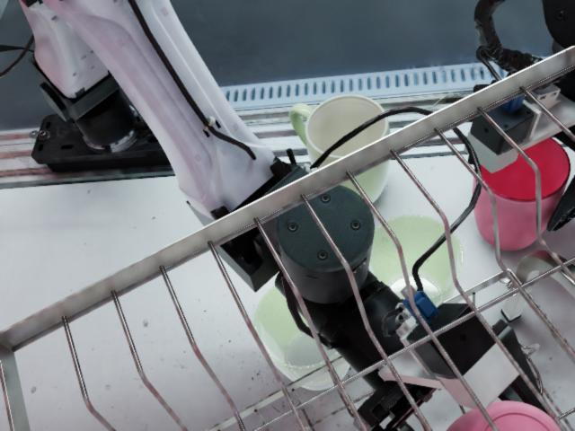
Q1. Is the camera more than 100 cm away from the spot at pixel column 132, row 143?
A1. Nope

Q2. How far is the silver dish rack at column 57, row 313 from where the picture was taken? No need to be exact. Reply in plain English.
A2. The scene depth at the silver dish rack at column 57, row 313 is 27 cm.

Q3. Not the pixel distance, the real one: how far is the spot at pixel column 364, row 274 from the silver dish rack at column 57, row 313? No need to be exact. Reply in plain English.
A3. distance from the spot at pixel column 364, row 274 to the silver dish rack at column 57, row 313 is roughly 19 cm

Q4. whats closer to the camera the spot at pixel column 193, row 257 or the spot at pixel column 364, row 274
Reply in plain English.
A4. In the depth comparison of the spot at pixel column 193, row 257 and the spot at pixel column 364, row 274, the closer one is the spot at pixel column 193, row 257.

